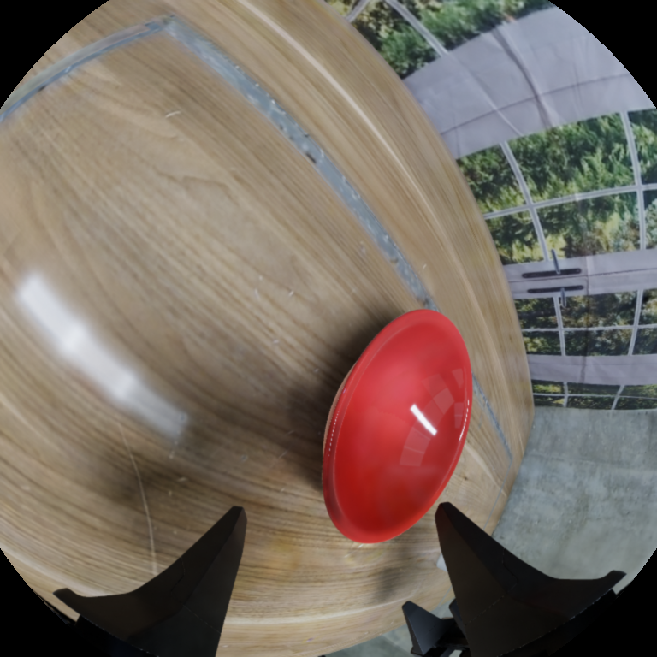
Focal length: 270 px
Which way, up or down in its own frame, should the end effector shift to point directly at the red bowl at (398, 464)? Down.
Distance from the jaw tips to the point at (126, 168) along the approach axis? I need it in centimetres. 5.0 cm.
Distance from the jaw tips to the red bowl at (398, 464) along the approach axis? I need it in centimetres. 10.0 cm.
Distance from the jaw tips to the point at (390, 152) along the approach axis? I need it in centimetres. 20.3 cm.
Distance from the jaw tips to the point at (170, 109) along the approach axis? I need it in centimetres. 7.1 cm.
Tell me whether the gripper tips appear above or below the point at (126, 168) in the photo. Below.
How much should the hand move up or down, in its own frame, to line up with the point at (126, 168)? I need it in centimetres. 15.5 cm up.
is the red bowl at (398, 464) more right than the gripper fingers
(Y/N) Y.
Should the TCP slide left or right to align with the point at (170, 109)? Left.
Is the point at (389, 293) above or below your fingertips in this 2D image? Above.
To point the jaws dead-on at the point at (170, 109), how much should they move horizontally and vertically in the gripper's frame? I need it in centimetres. 10.3 cm left, 20.0 cm up.
